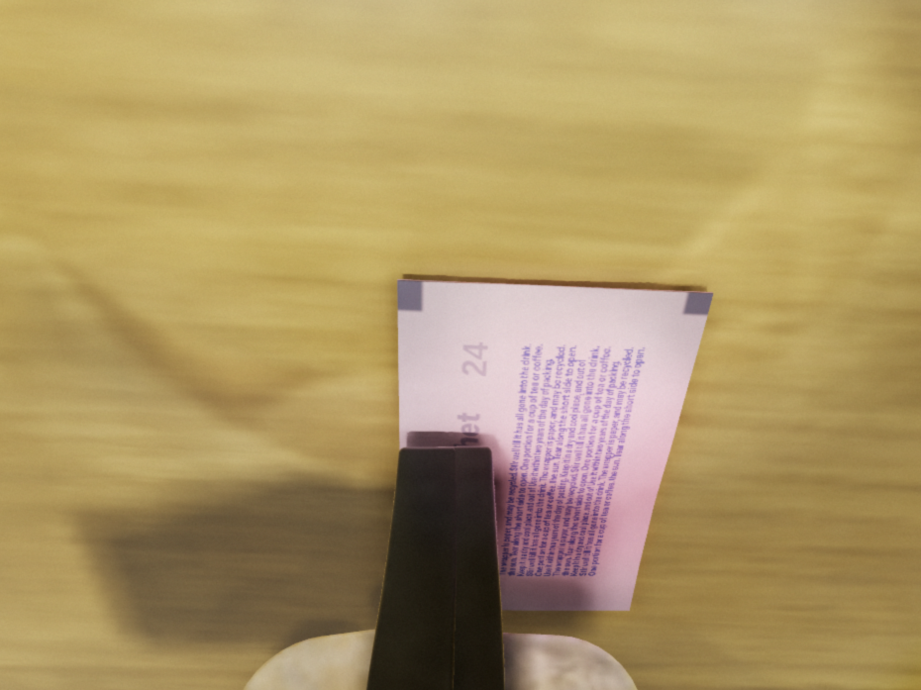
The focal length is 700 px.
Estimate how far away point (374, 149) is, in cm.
7.3
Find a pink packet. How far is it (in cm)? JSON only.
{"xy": [586, 359], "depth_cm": 8.2}
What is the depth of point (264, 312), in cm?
8.3
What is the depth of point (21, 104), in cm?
7.1
